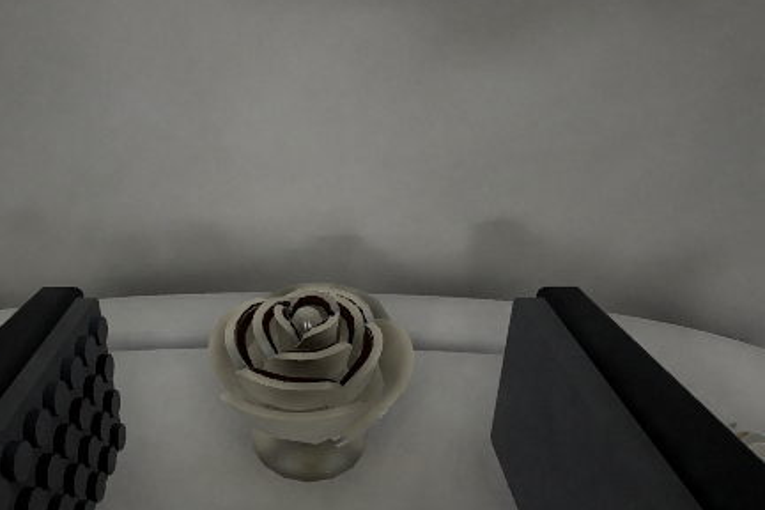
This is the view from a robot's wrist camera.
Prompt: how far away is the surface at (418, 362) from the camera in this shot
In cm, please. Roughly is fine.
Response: 10 cm.

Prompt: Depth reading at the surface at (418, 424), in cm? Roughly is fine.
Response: 9 cm.

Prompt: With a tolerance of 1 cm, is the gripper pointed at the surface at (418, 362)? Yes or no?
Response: No.

